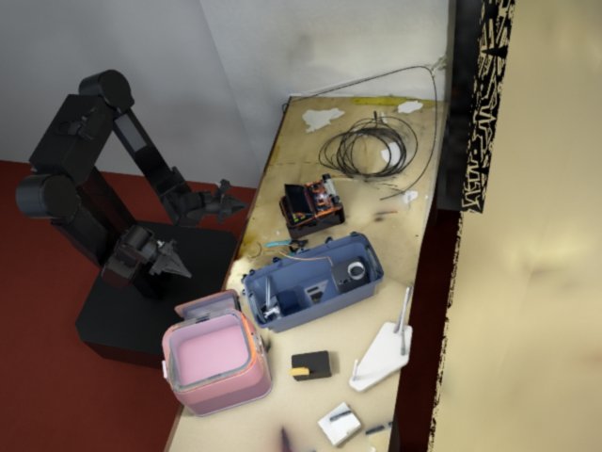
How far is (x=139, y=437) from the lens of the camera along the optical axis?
2433 mm

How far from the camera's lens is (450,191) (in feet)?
8.74

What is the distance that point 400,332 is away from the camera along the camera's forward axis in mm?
1682

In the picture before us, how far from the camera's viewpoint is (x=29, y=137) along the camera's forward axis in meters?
3.18

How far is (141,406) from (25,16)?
1.68 metres

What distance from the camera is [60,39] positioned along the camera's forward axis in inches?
96.75

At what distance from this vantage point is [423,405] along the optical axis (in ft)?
7.59

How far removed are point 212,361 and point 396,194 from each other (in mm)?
814

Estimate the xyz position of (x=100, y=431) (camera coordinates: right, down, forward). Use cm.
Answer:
(-84.2, 86.2, 247.5)

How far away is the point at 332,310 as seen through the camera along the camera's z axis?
5.767 ft

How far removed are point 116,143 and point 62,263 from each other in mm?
665

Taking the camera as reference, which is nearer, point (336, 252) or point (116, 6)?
point (336, 252)

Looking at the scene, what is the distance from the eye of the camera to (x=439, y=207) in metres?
2.79

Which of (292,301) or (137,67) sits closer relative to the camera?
(292,301)

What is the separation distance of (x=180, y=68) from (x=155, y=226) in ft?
2.40

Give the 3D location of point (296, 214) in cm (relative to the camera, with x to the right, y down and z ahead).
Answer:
(-1.3, -3.7, 184.8)
